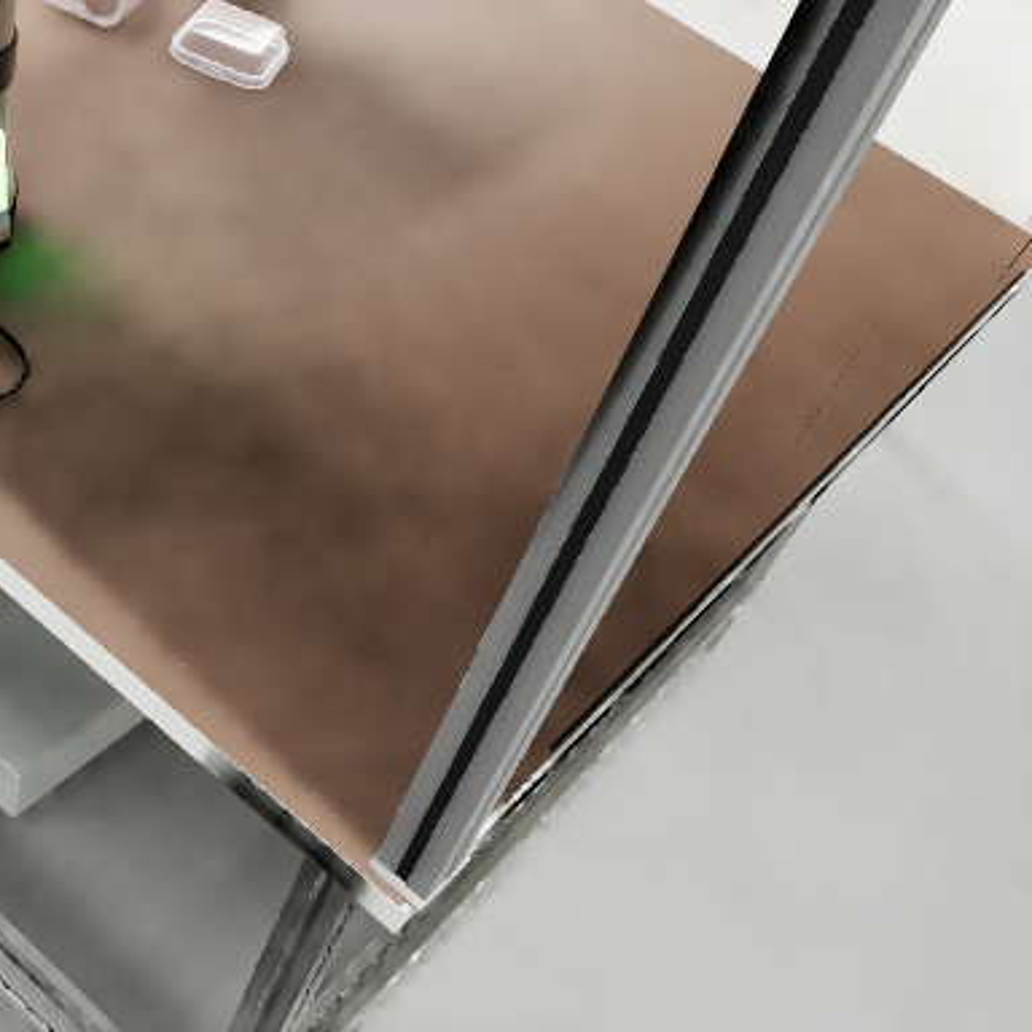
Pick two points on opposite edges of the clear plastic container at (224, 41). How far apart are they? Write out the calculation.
Actual span: about 10.3 cm
Opposite edges: (183, 25), (281, 64)
Apparent span = sqrt((281 - 183)^2 + (64 - 25)^2) = 105 px
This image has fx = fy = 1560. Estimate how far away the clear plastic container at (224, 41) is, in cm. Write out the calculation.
Distance from the camera = focal length * actual span / apparent span = 1560 * 10.3 / 105 = 153.0 cm
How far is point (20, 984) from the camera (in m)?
1.447
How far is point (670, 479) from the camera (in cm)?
71.0
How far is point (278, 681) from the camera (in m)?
1.022
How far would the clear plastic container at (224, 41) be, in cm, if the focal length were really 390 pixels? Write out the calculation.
Distance from the camera = focal length * actual span / apparent span = 390 * 10.3 / 105 = 38.3 cm
